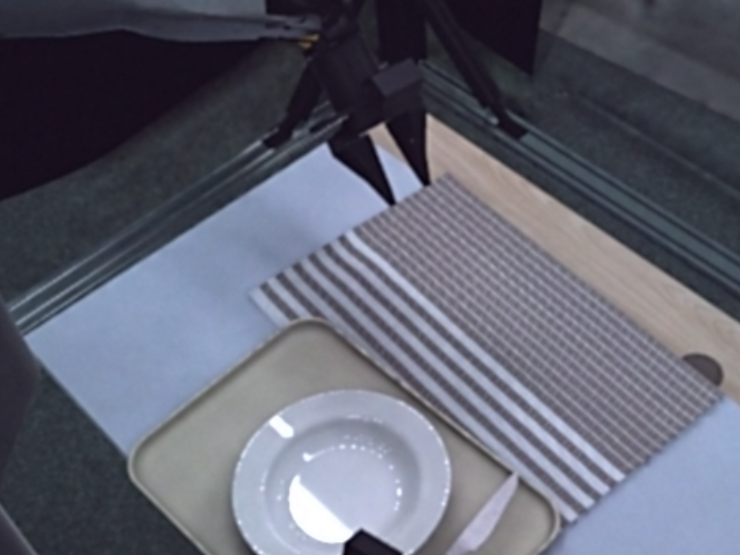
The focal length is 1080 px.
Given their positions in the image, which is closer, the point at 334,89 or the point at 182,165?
the point at 334,89

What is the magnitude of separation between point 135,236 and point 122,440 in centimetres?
117.7

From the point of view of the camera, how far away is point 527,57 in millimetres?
2491

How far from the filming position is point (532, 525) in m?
1.021

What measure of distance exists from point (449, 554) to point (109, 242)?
1451 millimetres

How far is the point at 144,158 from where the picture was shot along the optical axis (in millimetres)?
2440

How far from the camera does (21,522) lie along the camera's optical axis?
186.6cm

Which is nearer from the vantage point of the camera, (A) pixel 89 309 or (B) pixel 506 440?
(B) pixel 506 440

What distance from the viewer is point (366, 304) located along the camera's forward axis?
48.05 inches

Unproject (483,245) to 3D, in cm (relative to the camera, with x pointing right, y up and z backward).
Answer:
(13.3, 3.7, -126.4)

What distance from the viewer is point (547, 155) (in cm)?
231.8

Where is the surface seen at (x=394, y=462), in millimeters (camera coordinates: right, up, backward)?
(24, -184, -1068)

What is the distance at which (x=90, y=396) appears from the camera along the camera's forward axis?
1.172m

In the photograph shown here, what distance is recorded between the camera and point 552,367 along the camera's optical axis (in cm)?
114.3

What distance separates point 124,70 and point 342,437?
4.925 feet

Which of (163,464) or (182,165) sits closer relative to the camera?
(163,464)

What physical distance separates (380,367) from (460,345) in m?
0.095
